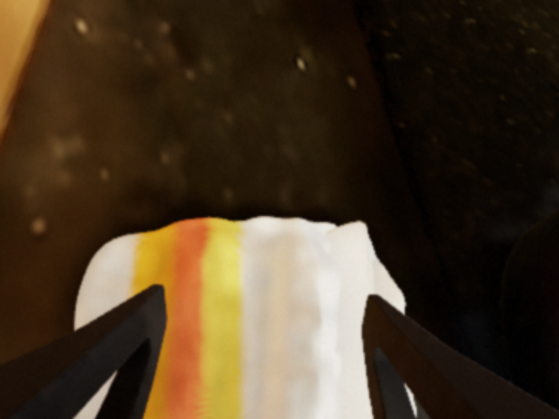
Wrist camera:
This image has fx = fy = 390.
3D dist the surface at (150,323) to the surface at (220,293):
5.4 centimetres.
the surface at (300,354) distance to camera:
12.8 centimetres.
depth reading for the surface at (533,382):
16.7 centimetres.
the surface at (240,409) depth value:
13.7 centimetres.
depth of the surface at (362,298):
15.9 centimetres.
